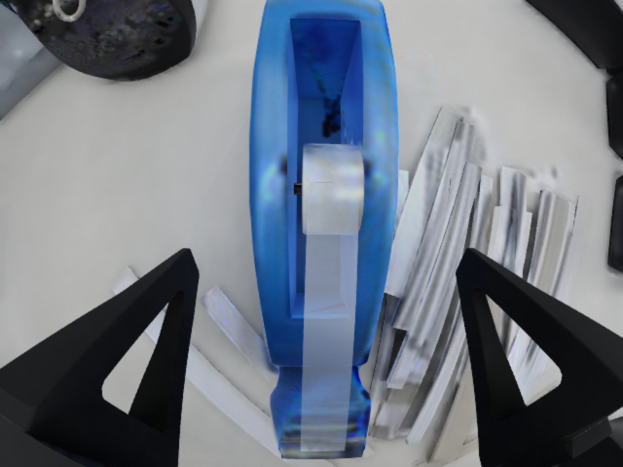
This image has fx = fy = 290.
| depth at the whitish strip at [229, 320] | 198 mm |
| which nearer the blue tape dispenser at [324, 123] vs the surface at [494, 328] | the surface at [494, 328] |
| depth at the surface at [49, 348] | 40 mm |
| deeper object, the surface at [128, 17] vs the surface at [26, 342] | the surface at [26, 342] |
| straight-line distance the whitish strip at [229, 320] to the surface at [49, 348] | 163 mm |
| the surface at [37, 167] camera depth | 195 mm |
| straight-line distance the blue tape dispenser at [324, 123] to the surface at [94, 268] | 218 mm |
